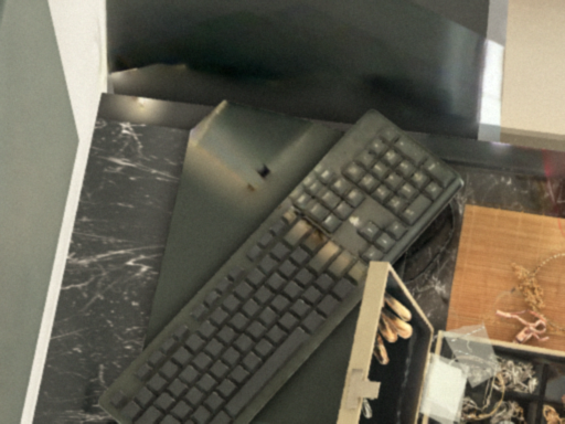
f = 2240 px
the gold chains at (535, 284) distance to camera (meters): 2.36
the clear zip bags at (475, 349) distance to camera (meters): 2.29
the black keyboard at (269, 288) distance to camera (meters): 2.33
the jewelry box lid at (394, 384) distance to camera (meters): 2.23
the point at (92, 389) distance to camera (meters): 2.34
